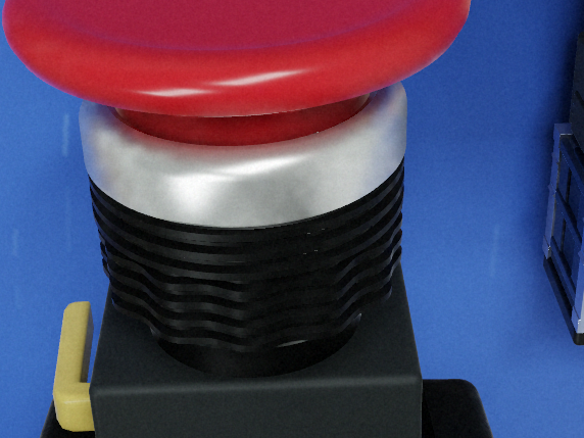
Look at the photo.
The distance between the lens and the red push button at (x=211, y=360) is 11.0 centimeters.
Looking through the camera, the spot at pixel (x=224, y=383) is about 11.0 centimeters away.
From the viewpoint of this photo, the spot at pixel (x=383, y=16) is 9.1 centimeters away.
The spot at pixel (x=137, y=31) has a depth from the camera of 9.0 centimeters.
The 3D distance between the spot at pixel (x=349, y=13) and the red push button at (x=211, y=360) comes to 3.6 centimeters.
